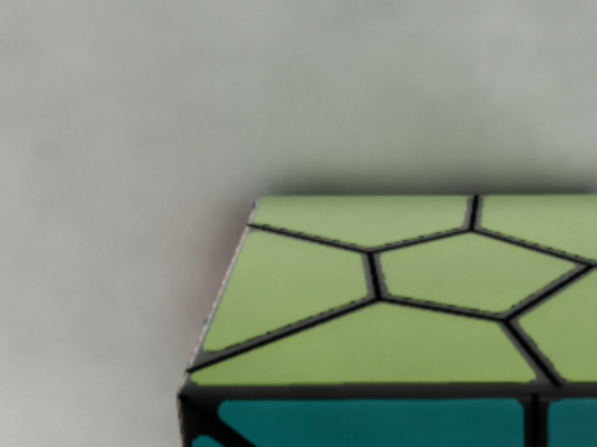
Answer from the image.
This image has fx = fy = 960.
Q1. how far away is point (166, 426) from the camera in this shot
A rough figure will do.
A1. Roughly 17cm.

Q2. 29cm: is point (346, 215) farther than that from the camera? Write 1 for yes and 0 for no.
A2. 0

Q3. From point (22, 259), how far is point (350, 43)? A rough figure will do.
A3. Roughly 6cm.

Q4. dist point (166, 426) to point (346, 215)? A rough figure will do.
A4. Roughly 6cm.

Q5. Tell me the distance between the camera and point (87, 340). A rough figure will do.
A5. Roughly 16cm.

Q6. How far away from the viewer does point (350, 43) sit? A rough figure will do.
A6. Roughly 14cm.

